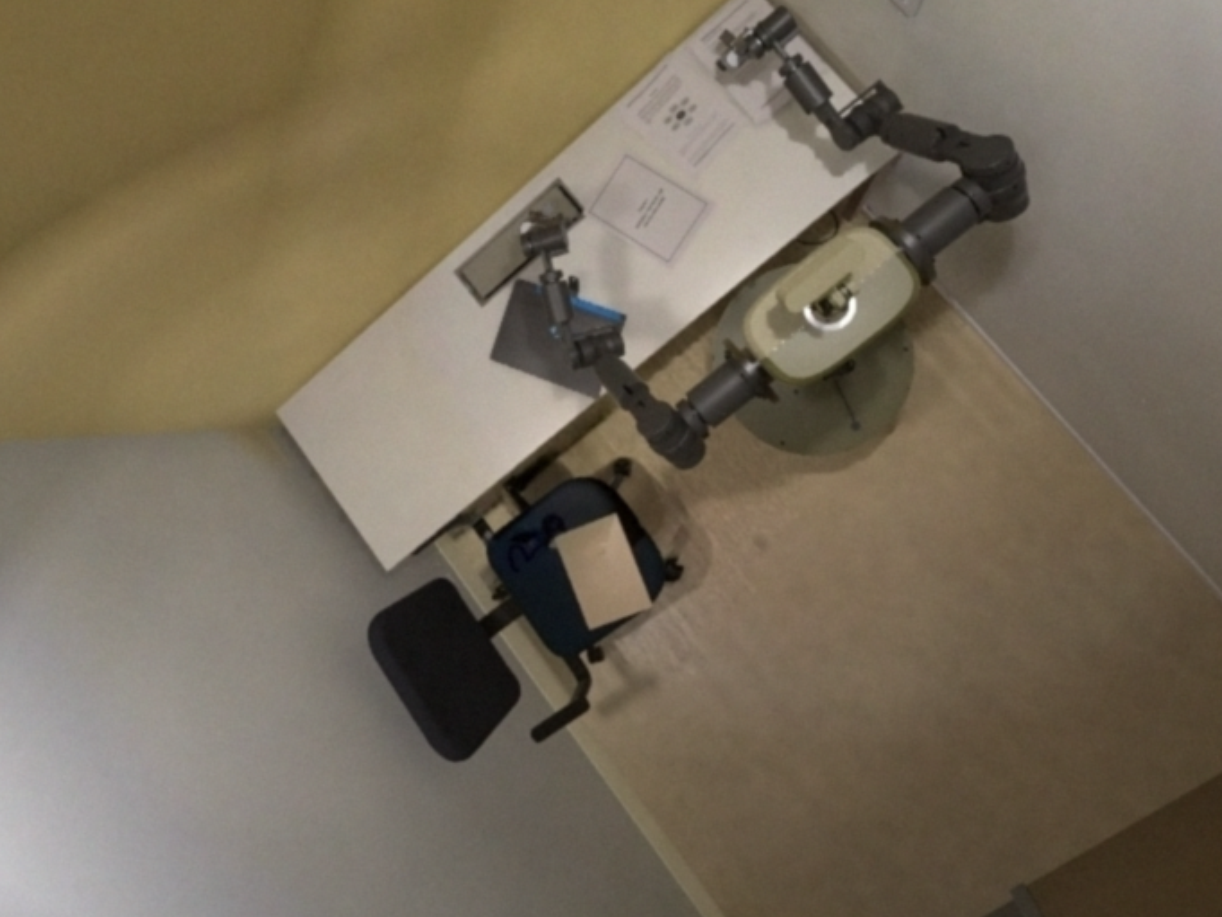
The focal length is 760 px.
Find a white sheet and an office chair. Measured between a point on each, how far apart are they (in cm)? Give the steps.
White sheet: at (670, 112), depth ≈ 203.8 cm
Office chair: at (408, 646), depth ≈ 196.1 cm
Gap in the image plane ≈ 157.6 cm
Depth gap = 203.8 - 196.1 = 7.7 cm
Straight-line distance = √(gap in the image plane² + depth gap²) = √(157.6² + 7.7²) = 157.8 cm
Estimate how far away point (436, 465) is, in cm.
220.0
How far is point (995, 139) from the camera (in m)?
1.387
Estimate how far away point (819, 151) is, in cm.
194.2
